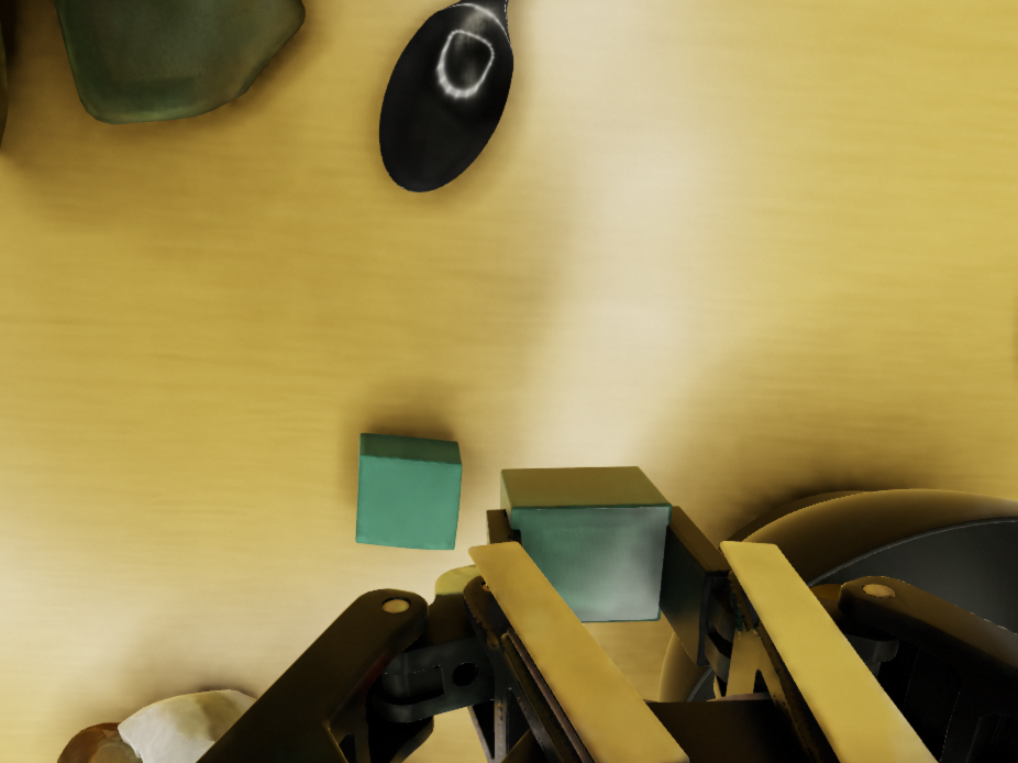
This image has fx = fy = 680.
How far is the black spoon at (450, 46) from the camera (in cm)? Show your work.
Real size ≈ 2.9 cm
Opposite edges: (413, 35), (513, 65)
Apparent size = √((513 - 413)² + (65 - 35)²) = 104 px
Distance from the camera = focal length · real size / apparent size = 680 · 2.9 / 104 = 19.0 cm
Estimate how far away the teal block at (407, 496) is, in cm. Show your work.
Real size ≈ 3.9 cm
Opposite edges: (404, 547), (412, 436)
Apparent size = √((412 - 404)² + (547 - 436)²) = 111 px
Distance from the camera = focal length · real size / apparent size = 680 · 3.9 / 111 = 23.9 cm
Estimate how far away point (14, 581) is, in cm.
26.1
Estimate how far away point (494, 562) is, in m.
0.117
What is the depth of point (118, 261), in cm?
21.3
